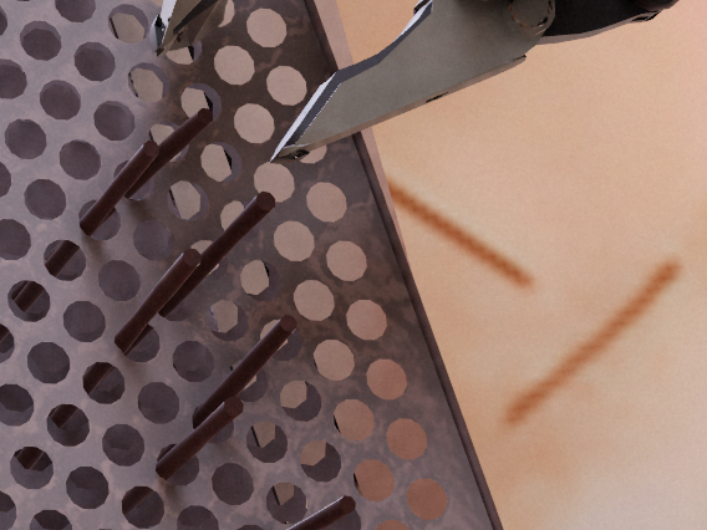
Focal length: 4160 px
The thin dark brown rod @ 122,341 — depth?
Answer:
746 mm or so.
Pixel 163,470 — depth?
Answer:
739 mm or so.
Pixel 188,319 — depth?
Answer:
755 mm or so.
